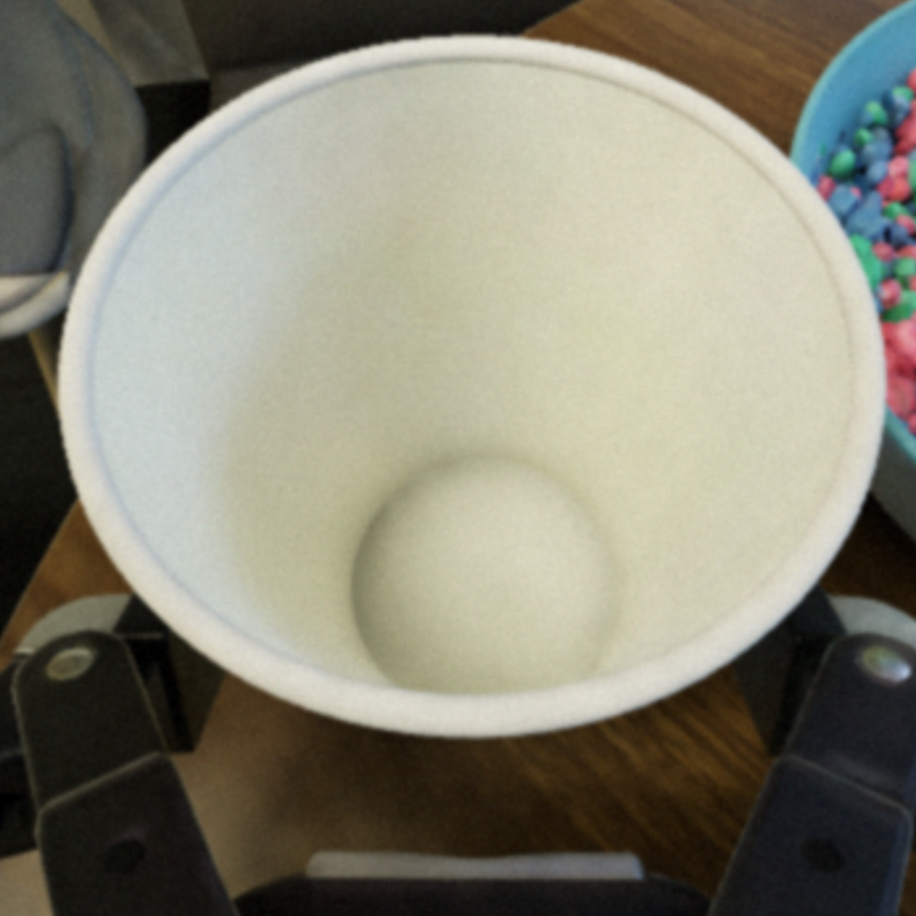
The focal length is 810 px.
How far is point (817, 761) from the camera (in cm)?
7.7
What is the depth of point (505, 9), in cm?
120.9
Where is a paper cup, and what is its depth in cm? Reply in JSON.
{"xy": [608, 405], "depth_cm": 15.8}
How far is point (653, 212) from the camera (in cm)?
11.9
